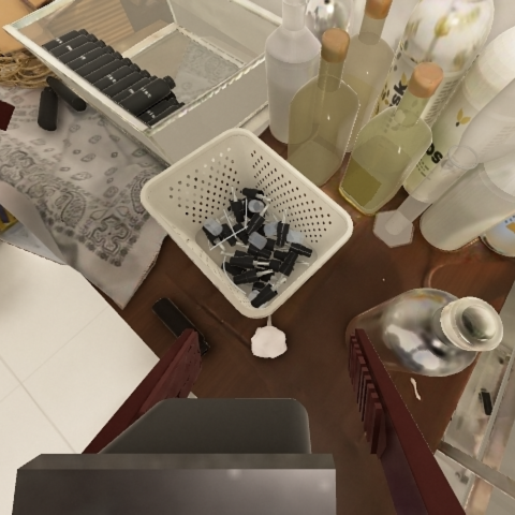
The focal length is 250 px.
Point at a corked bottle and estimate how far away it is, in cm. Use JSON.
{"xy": [320, 131], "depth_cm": 31.3}
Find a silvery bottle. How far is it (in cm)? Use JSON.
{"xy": [437, 319], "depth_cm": 17.2}
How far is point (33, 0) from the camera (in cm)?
40.8
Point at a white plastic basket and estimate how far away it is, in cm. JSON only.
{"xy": [343, 224], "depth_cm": 27.7}
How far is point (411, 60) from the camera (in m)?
0.276
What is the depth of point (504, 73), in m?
0.235
